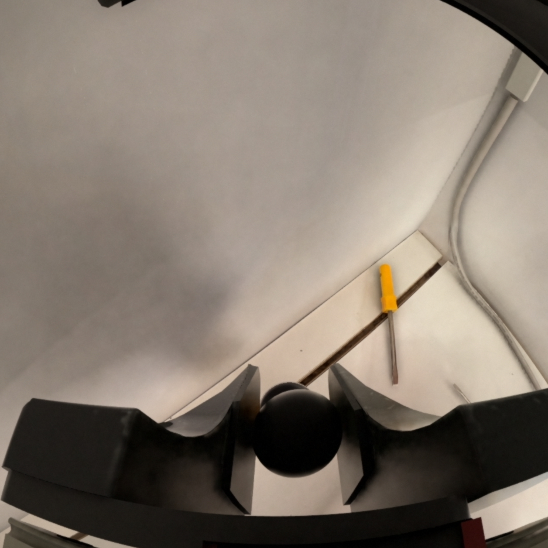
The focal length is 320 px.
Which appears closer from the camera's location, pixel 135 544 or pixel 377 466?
pixel 135 544

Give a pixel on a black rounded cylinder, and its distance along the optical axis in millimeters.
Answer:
[284,428], 89 millimeters

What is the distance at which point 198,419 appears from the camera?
7.7 cm

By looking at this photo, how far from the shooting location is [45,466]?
0.085 feet

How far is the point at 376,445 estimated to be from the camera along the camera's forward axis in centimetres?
6.7

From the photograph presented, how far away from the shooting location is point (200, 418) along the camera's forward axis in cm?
7.9

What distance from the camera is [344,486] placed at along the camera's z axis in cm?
9.6

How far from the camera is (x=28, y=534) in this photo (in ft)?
0.076

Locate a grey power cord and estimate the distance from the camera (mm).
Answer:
(500, 118), 201 mm

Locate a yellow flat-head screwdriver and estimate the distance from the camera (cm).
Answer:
[392, 308], 32.2 cm

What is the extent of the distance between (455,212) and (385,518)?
35.9 centimetres

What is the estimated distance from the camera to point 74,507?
2.3cm

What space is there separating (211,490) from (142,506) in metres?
0.045

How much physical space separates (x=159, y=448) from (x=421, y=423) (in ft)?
0.179

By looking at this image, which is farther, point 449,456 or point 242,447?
point 242,447

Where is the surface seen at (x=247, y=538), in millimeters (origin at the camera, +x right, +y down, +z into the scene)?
(-3, 25, 22)

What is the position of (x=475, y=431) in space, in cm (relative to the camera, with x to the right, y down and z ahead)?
(2.4, 1.8, 2.8)

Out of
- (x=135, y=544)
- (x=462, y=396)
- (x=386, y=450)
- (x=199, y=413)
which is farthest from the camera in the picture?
(x=462, y=396)

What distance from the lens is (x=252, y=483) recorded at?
0.104 meters
